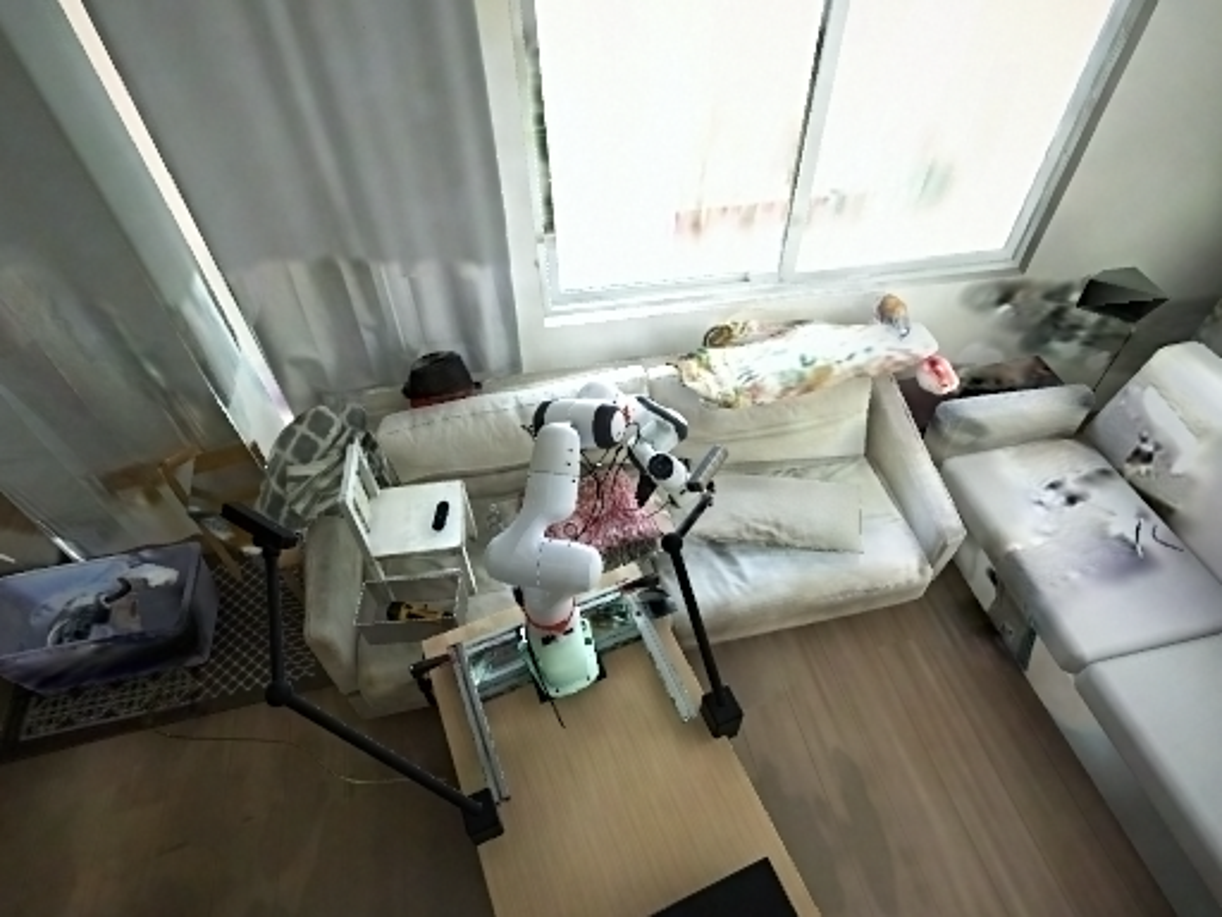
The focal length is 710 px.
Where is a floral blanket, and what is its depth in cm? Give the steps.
Location: (819, 354)
Opposite edges: (677, 370), (937, 346)
Apparent size = √((937 - 677)² + (370 - 346)²) = 261 px
Real size ≈ 95.3 cm
Depth = focal length · real size / apparent size = 710 · 95.3 / 261 = 259.2 cm
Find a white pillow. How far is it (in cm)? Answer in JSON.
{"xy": [774, 507], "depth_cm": 238.4}
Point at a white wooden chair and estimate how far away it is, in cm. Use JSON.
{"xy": [392, 521], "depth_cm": 220.2}
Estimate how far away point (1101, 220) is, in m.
2.533
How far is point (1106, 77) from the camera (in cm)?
218.6
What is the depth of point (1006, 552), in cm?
240.5
